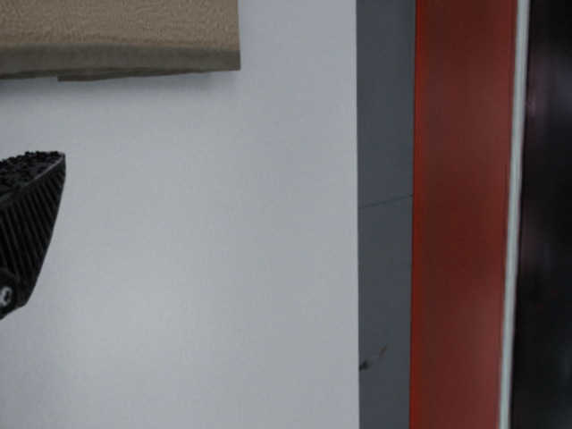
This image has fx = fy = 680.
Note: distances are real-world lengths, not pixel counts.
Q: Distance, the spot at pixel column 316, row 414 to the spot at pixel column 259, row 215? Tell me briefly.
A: approx 0.168 m
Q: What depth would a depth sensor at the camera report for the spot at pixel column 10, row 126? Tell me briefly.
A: Roughly 0.293 m.
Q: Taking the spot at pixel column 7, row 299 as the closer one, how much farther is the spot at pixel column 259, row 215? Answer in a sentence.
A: Depth difference is 0.270 m.
